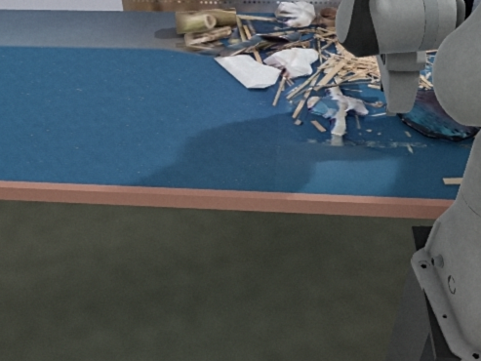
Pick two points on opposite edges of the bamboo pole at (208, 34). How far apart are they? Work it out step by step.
True size: about 10.3 cm
Endpoints: (185, 39), (231, 31)
Size in the image = sqrt((231 - 185)^2 + (39 - 31)^2) = 47 px
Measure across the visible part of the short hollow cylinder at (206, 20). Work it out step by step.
True size: about 13.6 cm
Endpoints: (175, 23), (236, 18)
Size in the image = sqrt((236 - 175)^2 + (23 - 18)^2) = 61 px
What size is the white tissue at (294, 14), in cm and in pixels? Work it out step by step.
True size: about 9.6 cm
Endpoints: (275, 14), (315, 14)
Size in the image = 315 - 275 = 40 px
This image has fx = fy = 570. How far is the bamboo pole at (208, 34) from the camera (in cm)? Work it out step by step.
Distance from the camera = focal length * true size / size in the image = 570 * 10.3 / 47 = 124.9 cm
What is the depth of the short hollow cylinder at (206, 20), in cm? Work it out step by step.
Distance from the camera = focal length * true size / size in the image = 570 * 13.6 / 61 = 127.1 cm
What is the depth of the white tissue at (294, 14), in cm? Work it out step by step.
Distance from the camera = focal length * true size / size in the image = 570 * 9.6 / 40 = 136.8 cm
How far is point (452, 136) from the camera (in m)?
0.989
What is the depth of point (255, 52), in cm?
122.7
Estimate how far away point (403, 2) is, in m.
0.801
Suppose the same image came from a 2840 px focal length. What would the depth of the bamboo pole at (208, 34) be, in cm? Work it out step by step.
Distance from the camera = focal length * true size / size in the image = 2840 * 10.3 / 47 = 622.4 cm
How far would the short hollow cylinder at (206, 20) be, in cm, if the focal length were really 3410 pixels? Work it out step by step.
Distance from the camera = focal length * true size / size in the image = 3410 * 13.6 / 61 = 760.3 cm
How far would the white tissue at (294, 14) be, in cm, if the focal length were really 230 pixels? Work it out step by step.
Distance from the camera = focal length * true size / size in the image = 230 * 9.6 / 40 = 55.2 cm
